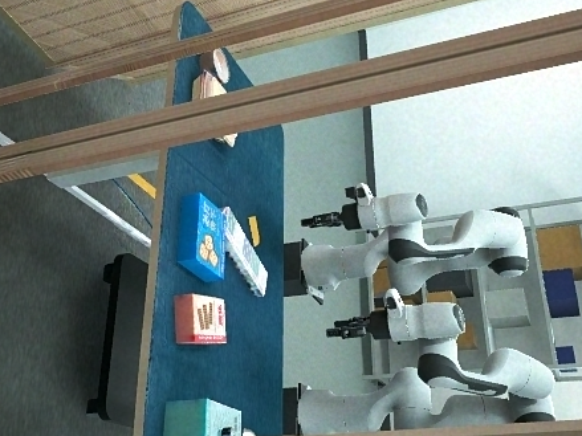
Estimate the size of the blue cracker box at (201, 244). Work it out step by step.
Physical size ≈ 19.5 cm
Endpoints: (199, 278), (204, 197)
Size in pixels = sqrt((204 - 199)^2 + (278 - 197)^2) = 81 px
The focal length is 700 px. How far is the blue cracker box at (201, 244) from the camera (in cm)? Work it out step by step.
Distance = focal length * physical size / size in pixels = 700 * 19.5 / 81 = 168.5 cm
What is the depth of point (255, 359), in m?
1.918
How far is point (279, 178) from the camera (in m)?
2.330
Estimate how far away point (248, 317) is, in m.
1.925
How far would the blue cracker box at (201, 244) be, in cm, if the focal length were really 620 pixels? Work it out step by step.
Distance = focal length * physical size / size in pixels = 620 * 19.5 / 81 = 149.3 cm
